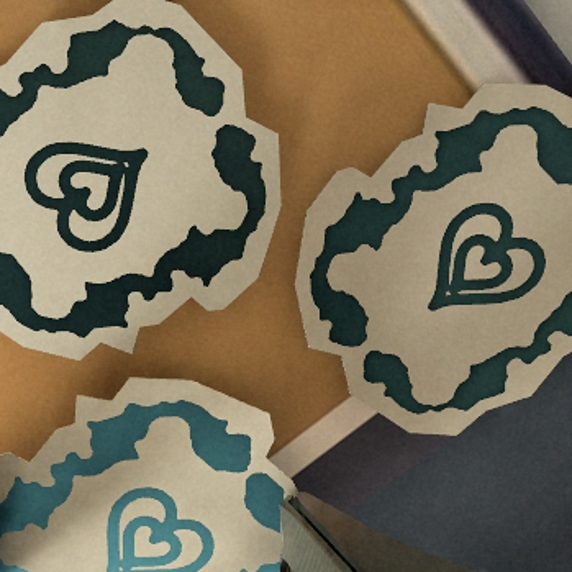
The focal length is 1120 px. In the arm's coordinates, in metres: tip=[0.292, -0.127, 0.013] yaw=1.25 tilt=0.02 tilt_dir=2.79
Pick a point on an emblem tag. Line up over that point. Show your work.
Emblem tag: at (82, 179)
Where the gripper would land: (140, 502)
Offset right in the image: about -0.008 m
Offset up in the image: about 0.060 m
Image right, in the arm's axes = (cos(yaw), sin(yaw)) = (cos(1.25), sin(1.25)) = (0.315, 0.949)
Image up, in the arm's axes = (-sin(yaw), cos(yaw)) = (-0.949, 0.315)
Move = offset right * image right + offset up * image up = -0.008 * (0.315, 0.949) + 0.060 * (-0.949, 0.315) = (-0.059, 0.011) m
Goal = tip + move = (0.292, -0.127) + (-0.059, 0.011) = (0.233, -0.116) m
Distance to move = sqrt((-0.059)^2 + 0.011^2) = 0.060 m
Lined up before the move (within 0.02 m)? 0.060 >= 0.02, so no
